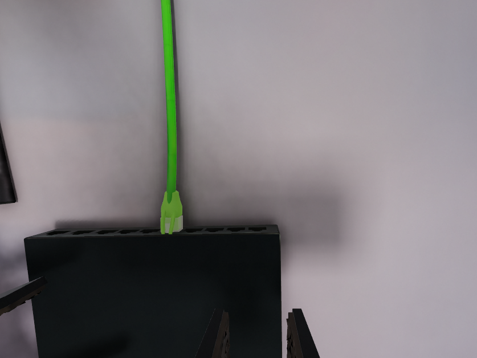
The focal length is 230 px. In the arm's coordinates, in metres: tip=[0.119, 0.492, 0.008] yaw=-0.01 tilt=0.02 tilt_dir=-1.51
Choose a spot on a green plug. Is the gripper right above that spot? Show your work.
Green plug: at (172, 217)
Where the gripper would land: (258, 288)
Error right in the picture ≈ -0.053 m
Error up in the picture ≈ 0.045 m
Picture right, in the arm's axes = (cos(yaw), sin(yaw)) = (cos(-0.01), sin(-0.01)) = (1.000, -0.010)
Picture up, in the arm's axes = (-sin(yaw), cos(yaw)) = (0.010, 1.000)
Move = error right × picture right + error up × picture up = -0.053 × (1.000, -0.010) + 0.045 × (0.010, 1.000) = (-0.053, 0.046) m
Target = tip + move = (0.119, 0.492) + (-0.053, 0.046) = (0.066, 0.538) m
Distance to move = √((-0.053)² + 0.046²) = 0.070 m
Lined up (within 0.02 m)? 0.070 ≥ 0.02, so no
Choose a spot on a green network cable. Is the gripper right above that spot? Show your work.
Green network cable: at (171, 149)
Where the gripper would land: (258, 288)
Error right in the picture ≈ -0.055 m
Error up in the picture ≈ 0.087 m
Picture right, in the arm's axes = (cos(yaw), sin(yaw)) = (cos(-0.01), sin(-0.01)) = (1.000, -0.010)
Picture up, in the arm's axes = (-sin(yaw), cos(yaw)) = (0.010, 1.000)
Move = error right × picture right + error up × picture up = -0.055 × (1.000, -0.010) + 0.087 × (0.010, 1.000) = (-0.054, 0.088) m
Target = tip + move = (0.119, 0.492) + (-0.054, 0.088) = (0.065, 0.580) m
Distance to move = √((-0.054)² + 0.088²) = 0.103 m
Lined up (within 0.02 m)? 0.103 ≥ 0.02, so no
